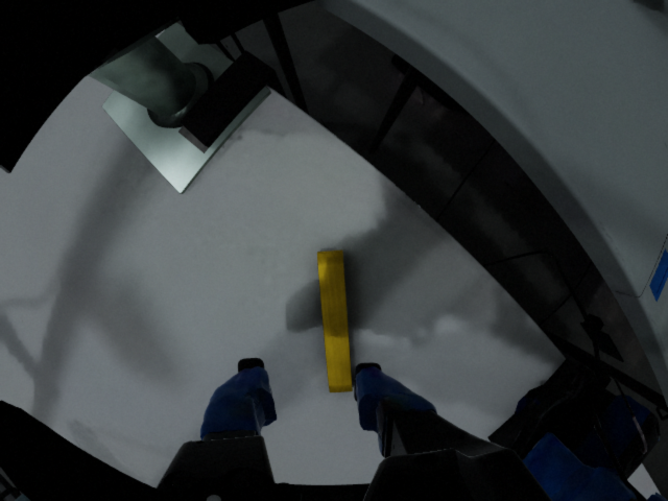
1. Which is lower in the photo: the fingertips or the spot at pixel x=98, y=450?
In the photo, the spot at pixel x=98, y=450 appears lower than the fingertips.
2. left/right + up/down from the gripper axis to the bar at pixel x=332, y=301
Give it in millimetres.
Shift 7 millimetres right and 23 millimetres up.
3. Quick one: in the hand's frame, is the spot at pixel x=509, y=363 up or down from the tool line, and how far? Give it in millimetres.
The gripper should go 24 millimetres down.
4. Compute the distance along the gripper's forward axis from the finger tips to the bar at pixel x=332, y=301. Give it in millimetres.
It's 38 millimetres.
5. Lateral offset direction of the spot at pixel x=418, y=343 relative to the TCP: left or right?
I'd say right.
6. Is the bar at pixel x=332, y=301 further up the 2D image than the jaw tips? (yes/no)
Yes.
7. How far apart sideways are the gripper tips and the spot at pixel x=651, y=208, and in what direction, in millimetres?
Maybe 267 millimetres right.
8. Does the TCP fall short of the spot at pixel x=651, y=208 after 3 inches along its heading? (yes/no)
No
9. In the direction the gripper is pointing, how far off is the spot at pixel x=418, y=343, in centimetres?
Estimated 4.6 centimetres.
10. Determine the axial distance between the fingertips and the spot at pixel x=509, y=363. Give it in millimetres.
44 millimetres from the fingertips.
